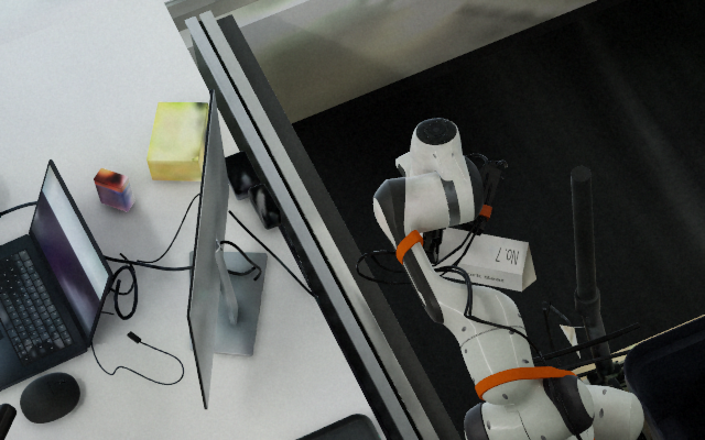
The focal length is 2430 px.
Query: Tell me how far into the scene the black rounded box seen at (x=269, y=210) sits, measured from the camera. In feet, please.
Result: 16.7 feet
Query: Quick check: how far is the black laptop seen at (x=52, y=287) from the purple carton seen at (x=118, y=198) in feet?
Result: 0.8 feet
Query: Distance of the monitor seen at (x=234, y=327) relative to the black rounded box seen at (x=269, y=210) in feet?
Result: 0.9 feet
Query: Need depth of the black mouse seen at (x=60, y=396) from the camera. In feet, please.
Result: 15.9 feet
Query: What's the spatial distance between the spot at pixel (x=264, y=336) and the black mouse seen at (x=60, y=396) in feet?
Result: 1.4 feet
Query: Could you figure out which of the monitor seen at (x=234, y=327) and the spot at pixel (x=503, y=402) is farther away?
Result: The monitor seen at (x=234, y=327)
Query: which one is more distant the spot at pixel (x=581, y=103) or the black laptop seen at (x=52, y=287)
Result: The spot at pixel (x=581, y=103)
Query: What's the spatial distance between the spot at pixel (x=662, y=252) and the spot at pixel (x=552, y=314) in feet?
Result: 1.0 feet
